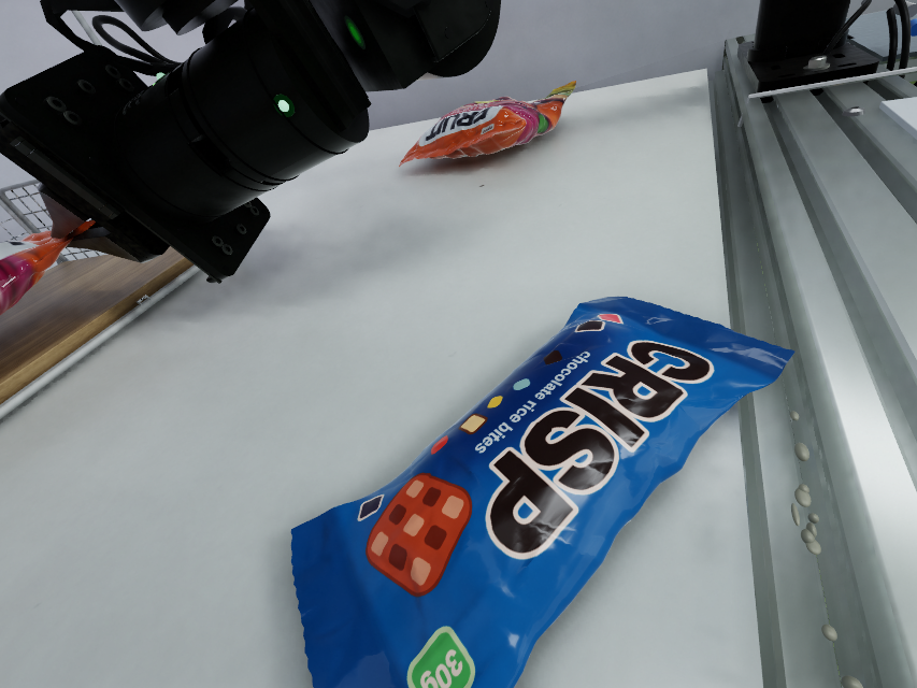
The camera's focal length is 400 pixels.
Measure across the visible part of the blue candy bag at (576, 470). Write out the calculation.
Actual size ~ 13.2 cm
Edge pixels: (311, 679), (749, 336)
Apparent size = sqrt((749 - 311)**2 + (679 - 336)**2) = 556 px
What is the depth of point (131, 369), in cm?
21.5
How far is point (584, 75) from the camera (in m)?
0.593
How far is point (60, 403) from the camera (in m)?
0.204
